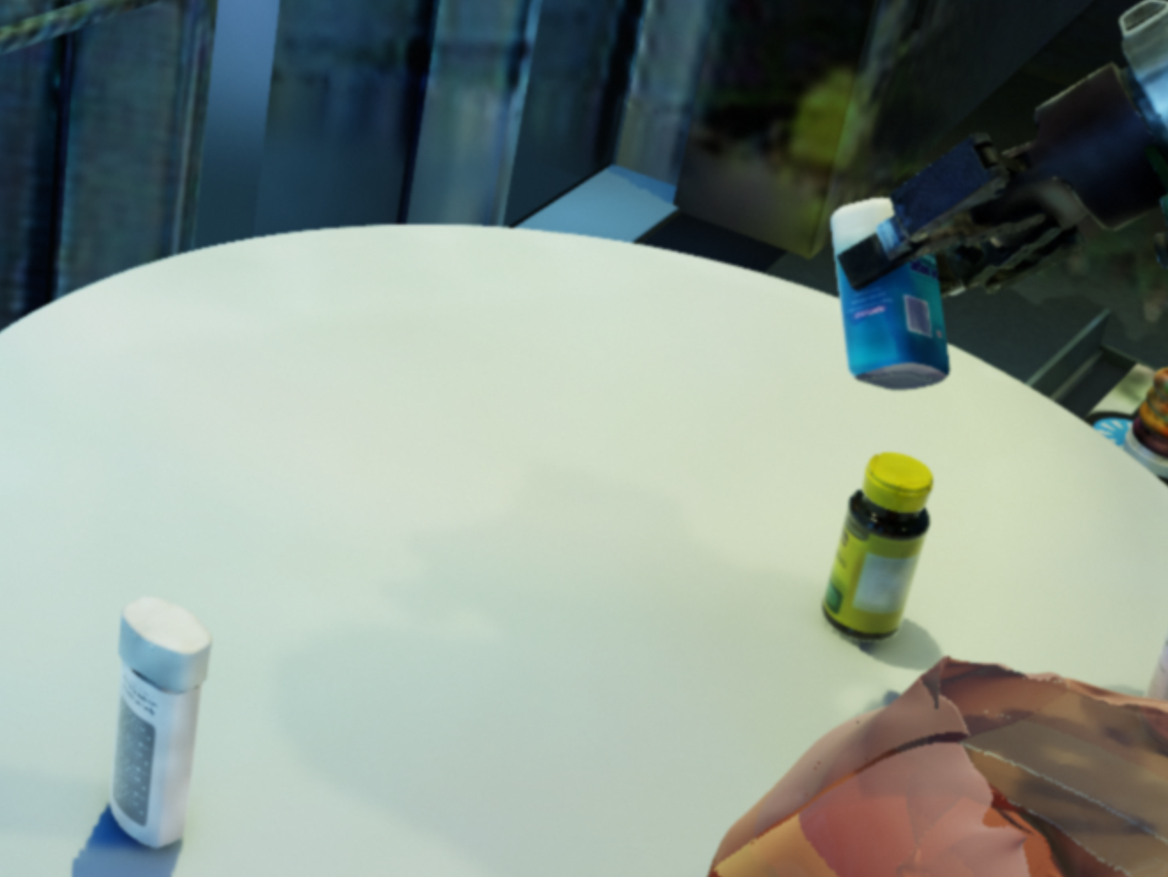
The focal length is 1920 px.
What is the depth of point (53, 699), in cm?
100.8
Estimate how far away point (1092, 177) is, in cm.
95.0
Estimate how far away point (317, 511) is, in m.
1.198
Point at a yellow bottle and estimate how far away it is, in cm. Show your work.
Pixel: (857, 612)
Edge pixels: (834, 556), (913, 579)
Apparent span = sqrt((913 - 834)**2 + (579 - 556)**2) = 82 px
Real span ~ 4.9 cm
Depth = focal length * real span / apparent span = 1920 * 4.9 / 82 = 114.7 cm
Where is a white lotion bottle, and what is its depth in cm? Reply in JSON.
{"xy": [145, 768], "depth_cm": 90.6}
